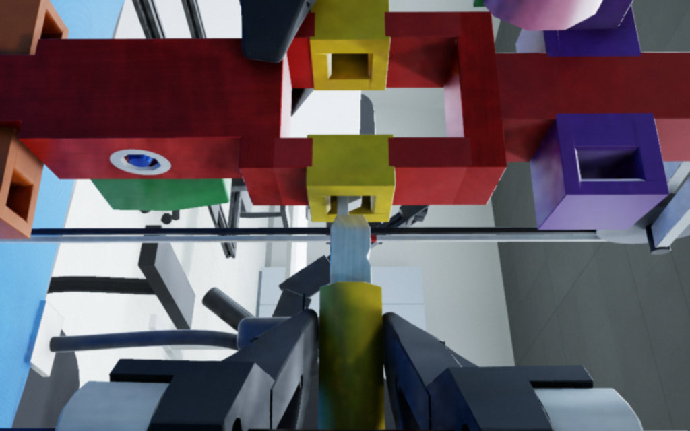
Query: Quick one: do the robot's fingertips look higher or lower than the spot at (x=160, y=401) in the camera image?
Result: higher
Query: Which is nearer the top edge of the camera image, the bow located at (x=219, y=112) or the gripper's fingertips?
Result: the bow located at (x=219, y=112)
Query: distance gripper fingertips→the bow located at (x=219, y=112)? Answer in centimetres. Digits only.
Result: 7.7
